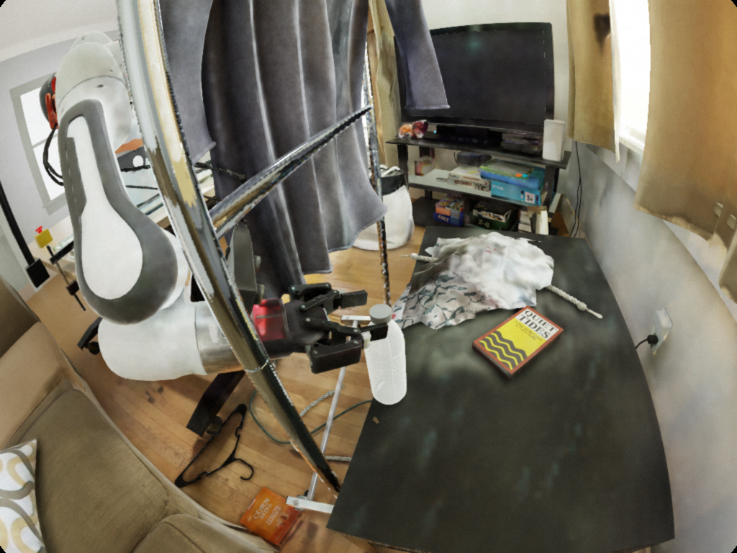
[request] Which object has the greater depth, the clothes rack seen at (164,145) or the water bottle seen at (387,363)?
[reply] Comparing the water bottle seen at (387,363) and the clothes rack seen at (164,145), the more distant object is the water bottle.
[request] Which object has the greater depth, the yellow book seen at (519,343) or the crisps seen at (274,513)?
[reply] Comparing the crisps seen at (274,513) and the yellow book seen at (519,343), the more distant object is the crisps.
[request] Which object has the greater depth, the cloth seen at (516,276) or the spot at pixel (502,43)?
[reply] Comparing the spot at pixel (502,43) and the cloth seen at (516,276), the more distant object is the spot at pixel (502,43).
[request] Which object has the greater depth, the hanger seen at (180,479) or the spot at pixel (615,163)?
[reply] Comparing the spot at pixel (615,163) and the hanger seen at (180,479), the more distant object is the spot at pixel (615,163).
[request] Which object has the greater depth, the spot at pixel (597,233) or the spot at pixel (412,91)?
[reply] Comparing the spot at pixel (412,91) and the spot at pixel (597,233), the more distant object is the spot at pixel (597,233).
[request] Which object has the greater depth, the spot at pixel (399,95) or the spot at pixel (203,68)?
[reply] Comparing the spot at pixel (203,68) and the spot at pixel (399,95), the more distant object is the spot at pixel (399,95).
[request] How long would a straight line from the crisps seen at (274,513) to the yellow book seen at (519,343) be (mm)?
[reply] The actual distance between the crisps seen at (274,513) and the yellow book seen at (519,343) is close to 784 mm.
